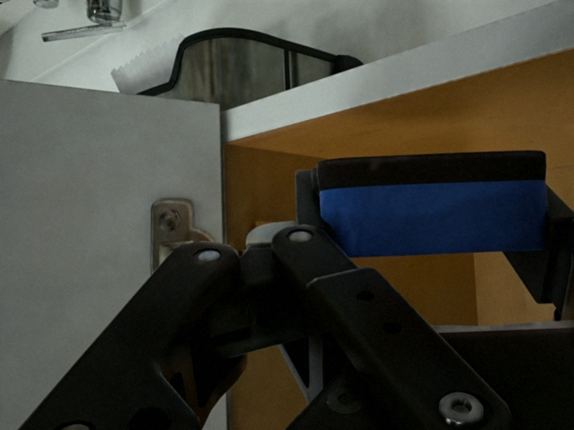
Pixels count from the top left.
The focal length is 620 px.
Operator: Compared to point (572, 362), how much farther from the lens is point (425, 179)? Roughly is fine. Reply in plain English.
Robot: Around 0.04 m, I think.
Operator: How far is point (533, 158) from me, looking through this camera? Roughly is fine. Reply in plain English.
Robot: The depth is 0.13 m.
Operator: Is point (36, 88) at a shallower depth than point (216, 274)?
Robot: no
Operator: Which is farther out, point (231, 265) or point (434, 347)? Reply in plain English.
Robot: Point (231, 265).
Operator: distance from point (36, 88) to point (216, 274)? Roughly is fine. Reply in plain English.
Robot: Straight line: 0.23 m.
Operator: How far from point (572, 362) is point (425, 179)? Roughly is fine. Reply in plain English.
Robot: The distance is about 0.05 m.
